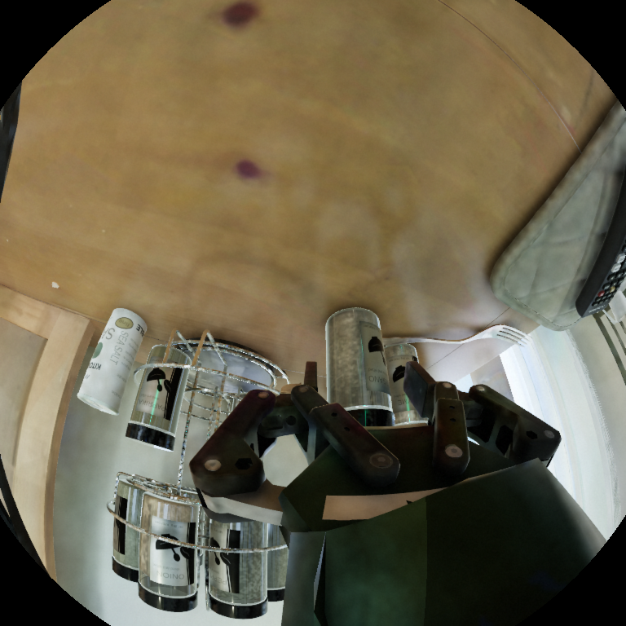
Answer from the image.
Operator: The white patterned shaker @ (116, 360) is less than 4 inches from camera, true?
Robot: Nope
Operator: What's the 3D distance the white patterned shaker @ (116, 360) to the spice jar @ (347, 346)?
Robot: About 7.3 inches
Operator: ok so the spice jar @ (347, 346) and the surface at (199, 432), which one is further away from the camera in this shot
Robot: The surface at (199, 432)
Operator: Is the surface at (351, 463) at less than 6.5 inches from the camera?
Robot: Yep
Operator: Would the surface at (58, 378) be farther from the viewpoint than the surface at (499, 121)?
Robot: Yep
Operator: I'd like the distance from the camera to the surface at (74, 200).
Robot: About 4.1 inches
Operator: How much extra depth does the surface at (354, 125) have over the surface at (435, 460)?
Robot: About 1.0 inches
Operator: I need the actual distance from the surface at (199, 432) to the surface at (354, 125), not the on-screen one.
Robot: About 14.1 inches
